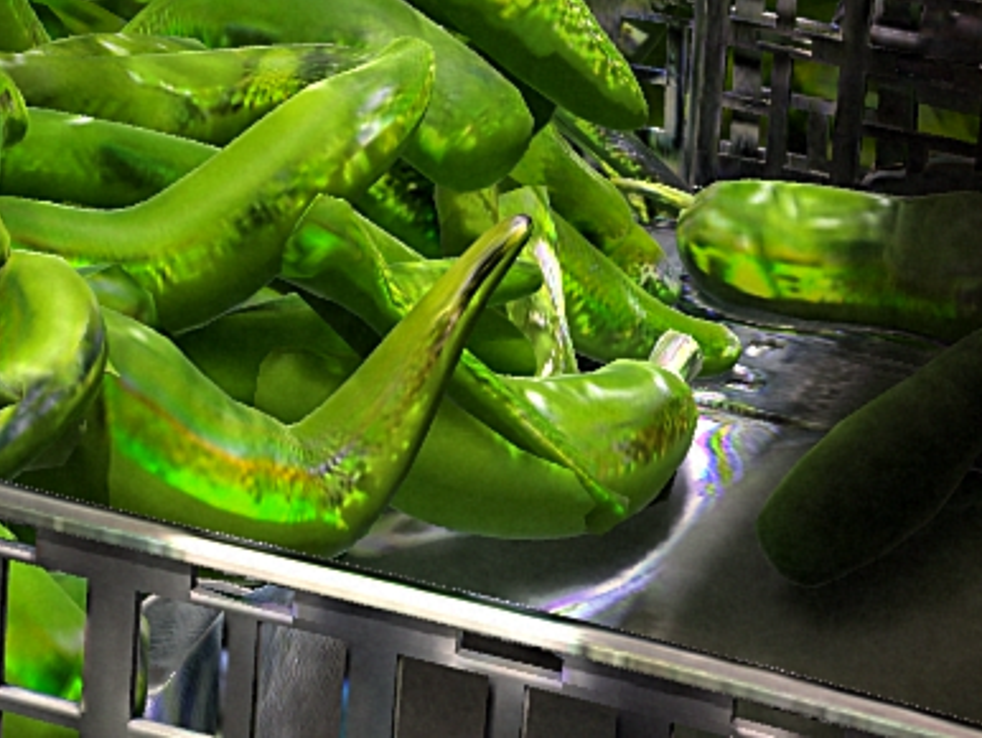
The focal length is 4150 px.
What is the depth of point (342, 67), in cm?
103.3
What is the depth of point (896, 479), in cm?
101.8
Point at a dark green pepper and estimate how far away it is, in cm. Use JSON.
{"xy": [894, 446], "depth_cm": 102.5}
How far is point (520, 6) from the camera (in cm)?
106.2
